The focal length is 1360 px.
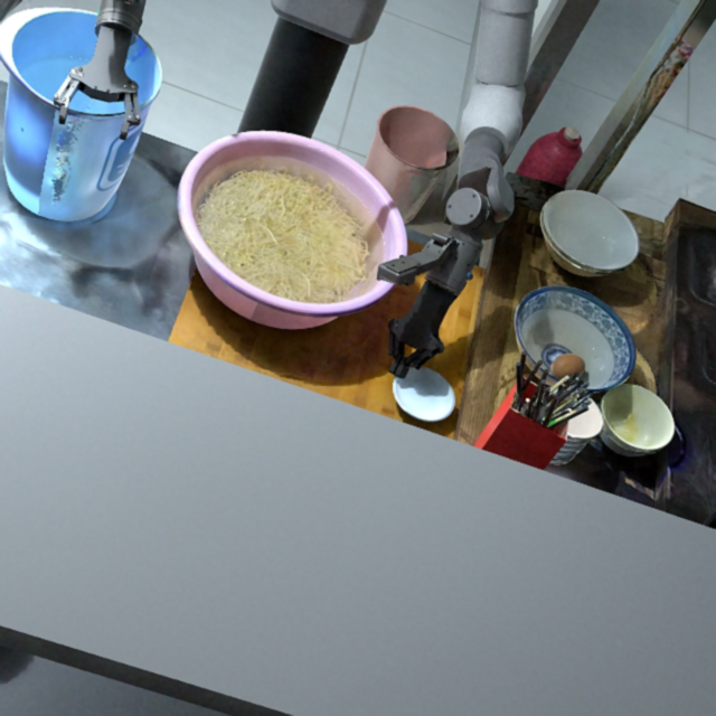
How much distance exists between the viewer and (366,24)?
2.184m

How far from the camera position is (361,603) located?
1.049 metres

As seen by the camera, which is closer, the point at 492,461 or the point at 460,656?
the point at 460,656

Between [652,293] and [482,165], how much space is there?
0.462 m

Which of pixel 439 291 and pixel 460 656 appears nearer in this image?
pixel 460 656

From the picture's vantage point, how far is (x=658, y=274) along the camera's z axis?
2319 millimetres

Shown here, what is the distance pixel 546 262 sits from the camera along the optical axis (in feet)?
7.376

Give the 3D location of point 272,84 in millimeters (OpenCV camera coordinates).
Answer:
(-147, -469, 2337)

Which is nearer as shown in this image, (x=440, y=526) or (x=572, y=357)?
(x=440, y=526)

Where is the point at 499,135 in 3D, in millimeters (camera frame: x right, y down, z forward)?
(216, -339, 2082)

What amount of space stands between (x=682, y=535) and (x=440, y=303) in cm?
82.5

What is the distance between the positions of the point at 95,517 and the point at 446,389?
1.048 meters

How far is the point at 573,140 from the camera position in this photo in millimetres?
3183

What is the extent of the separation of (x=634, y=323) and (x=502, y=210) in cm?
41.5

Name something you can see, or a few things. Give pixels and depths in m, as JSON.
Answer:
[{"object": "small white saucer", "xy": [420, 387], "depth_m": 2.009}, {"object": "small cream bowl", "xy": [624, 413], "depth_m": 2.069}]

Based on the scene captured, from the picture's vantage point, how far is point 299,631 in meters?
1.018

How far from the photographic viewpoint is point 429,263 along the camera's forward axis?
6.273ft

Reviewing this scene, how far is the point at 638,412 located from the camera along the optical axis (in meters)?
2.071
